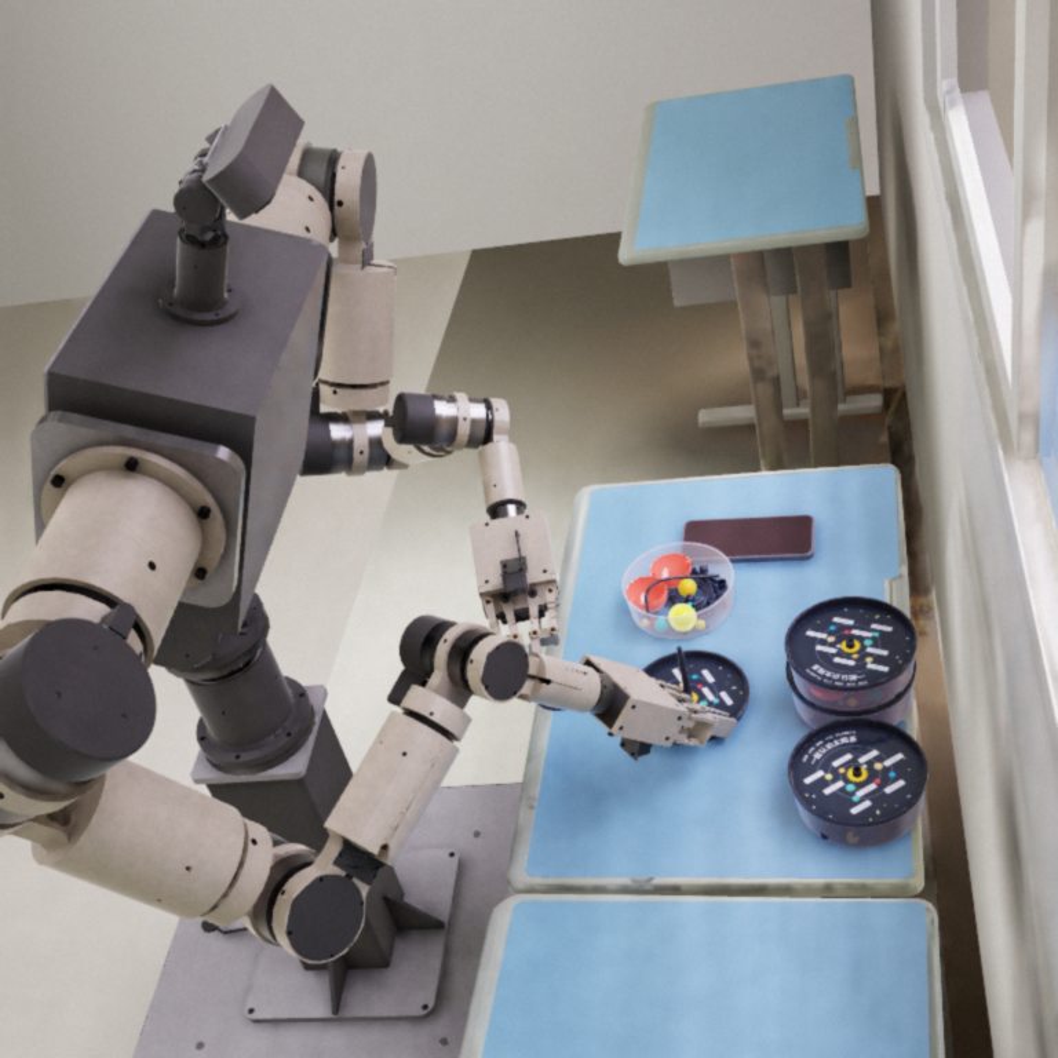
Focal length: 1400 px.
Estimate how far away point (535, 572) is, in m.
1.437
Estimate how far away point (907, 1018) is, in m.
1.155
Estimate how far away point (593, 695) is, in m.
1.259
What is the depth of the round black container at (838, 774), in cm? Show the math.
Real size ≈ 12.8 cm
Edge pixels: (787, 772), (928, 772)
Size in the image = 928 − 787 = 141 px
Depth = focal length × real size / size in the image = 1400 × 12.8 / 141 = 127.1 cm
